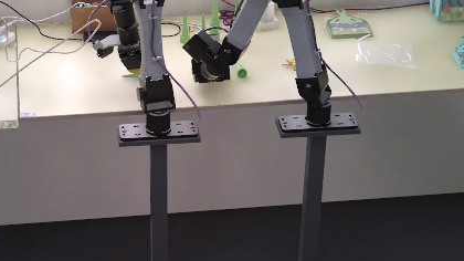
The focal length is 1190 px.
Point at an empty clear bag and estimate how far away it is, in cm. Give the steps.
Location: (369, 53)
Endpoints: (358, 47), (412, 54)
Apparent size = √((412 - 358)² + (54 - 47)²) = 54 px
Real size ≈ 15.9 cm
Depth = focal length × real size / apparent size = 1190 × 15.9 / 54 = 350.4 cm
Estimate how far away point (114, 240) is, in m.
3.949
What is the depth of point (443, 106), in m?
4.001
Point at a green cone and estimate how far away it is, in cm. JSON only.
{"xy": [183, 35], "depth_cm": 352.2}
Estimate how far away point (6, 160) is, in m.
3.886
